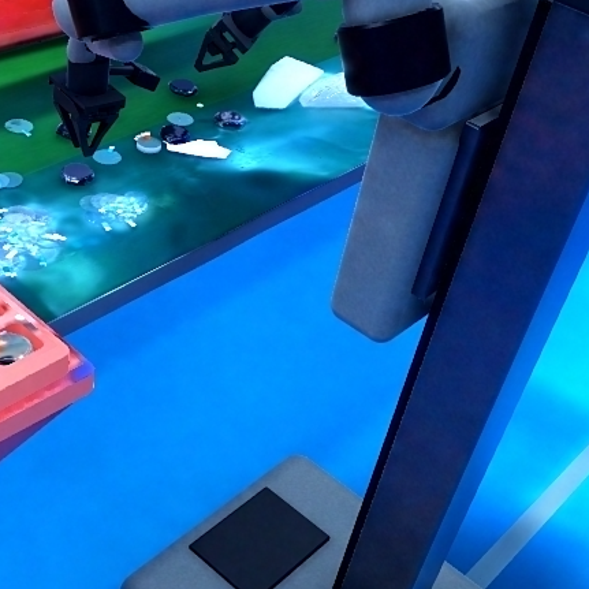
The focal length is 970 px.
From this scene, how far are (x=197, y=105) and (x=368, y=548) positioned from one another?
0.797 meters

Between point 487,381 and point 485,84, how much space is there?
1.084 feet

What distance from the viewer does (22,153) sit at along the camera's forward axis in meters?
1.464

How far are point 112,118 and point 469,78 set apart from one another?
56.6cm

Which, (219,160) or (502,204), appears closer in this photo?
(502,204)

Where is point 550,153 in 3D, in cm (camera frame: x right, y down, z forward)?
(24.4, -13.4, 96.4)

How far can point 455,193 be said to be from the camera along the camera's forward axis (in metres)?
1.038

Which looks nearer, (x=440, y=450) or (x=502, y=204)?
(x=502, y=204)

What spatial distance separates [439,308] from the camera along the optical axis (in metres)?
1.133

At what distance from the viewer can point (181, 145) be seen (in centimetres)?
155.3

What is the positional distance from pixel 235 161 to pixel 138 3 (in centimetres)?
66.0

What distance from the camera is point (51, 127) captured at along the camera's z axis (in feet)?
5.049

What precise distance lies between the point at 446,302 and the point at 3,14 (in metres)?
1.013

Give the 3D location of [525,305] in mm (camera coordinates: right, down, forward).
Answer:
(242, 12, 1047)

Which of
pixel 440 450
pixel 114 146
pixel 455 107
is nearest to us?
pixel 455 107

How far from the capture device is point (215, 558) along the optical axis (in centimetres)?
157.1

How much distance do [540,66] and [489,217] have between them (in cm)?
16.6

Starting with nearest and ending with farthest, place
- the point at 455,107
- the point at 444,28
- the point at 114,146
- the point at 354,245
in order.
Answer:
the point at 444,28 < the point at 455,107 < the point at 354,245 < the point at 114,146

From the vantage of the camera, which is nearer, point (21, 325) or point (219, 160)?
point (21, 325)

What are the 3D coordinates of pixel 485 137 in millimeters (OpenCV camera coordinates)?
(192, -158, 1011)

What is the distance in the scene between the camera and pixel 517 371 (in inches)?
44.44

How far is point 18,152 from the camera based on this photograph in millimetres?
1465

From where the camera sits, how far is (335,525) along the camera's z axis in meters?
1.684
